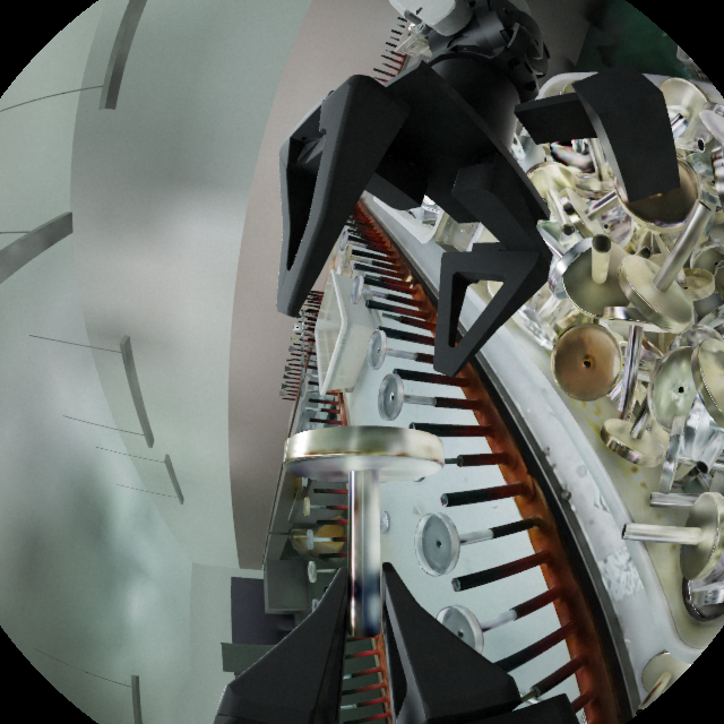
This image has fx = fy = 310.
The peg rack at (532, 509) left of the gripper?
No
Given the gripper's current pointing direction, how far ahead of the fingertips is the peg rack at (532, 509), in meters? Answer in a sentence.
Along where the gripper points, the separation between its tips and the peg rack at (532, 509) is 0.197 m.
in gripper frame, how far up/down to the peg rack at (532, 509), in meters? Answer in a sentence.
The gripper's vertical error to the peg rack at (532, 509), expressed in its own frame, is 0.135 m down.
